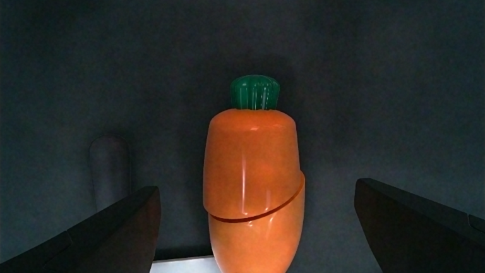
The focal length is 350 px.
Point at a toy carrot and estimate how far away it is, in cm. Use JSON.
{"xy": [262, 141], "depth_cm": 10.8}
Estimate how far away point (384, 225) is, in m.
0.091
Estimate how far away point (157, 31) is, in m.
0.134
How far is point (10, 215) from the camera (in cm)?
14.4
